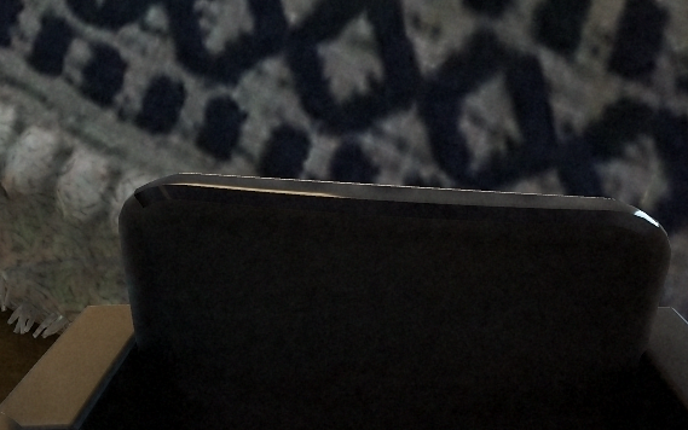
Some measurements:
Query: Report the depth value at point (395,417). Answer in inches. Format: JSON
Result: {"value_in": 4.3}
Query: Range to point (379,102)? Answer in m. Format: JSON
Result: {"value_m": 0.361}
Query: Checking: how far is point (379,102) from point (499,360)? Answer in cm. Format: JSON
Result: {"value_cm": 26.1}
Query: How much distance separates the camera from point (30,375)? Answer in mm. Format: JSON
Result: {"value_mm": 100}
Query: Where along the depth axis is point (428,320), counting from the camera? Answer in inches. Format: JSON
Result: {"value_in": 4.0}
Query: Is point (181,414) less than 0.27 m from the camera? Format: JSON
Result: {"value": true}
